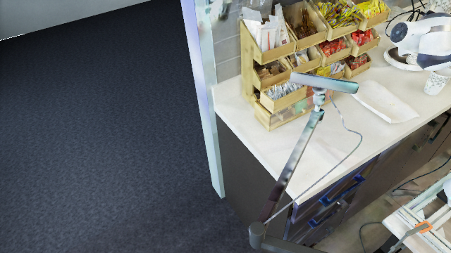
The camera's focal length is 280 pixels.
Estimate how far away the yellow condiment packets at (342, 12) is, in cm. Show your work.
Physical size ~ 15.1 cm
Opposite edges: (323, 15), (359, 10)
Apparent size = sqrt((359 - 323)**2 + (15 - 10)**2) = 36 px
Distance from the camera = focal length * physical size / apparent size = 280 * 15.1 / 36 = 117.4 cm
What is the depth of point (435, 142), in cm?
163.6
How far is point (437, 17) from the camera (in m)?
0.88
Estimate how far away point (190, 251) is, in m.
1.69
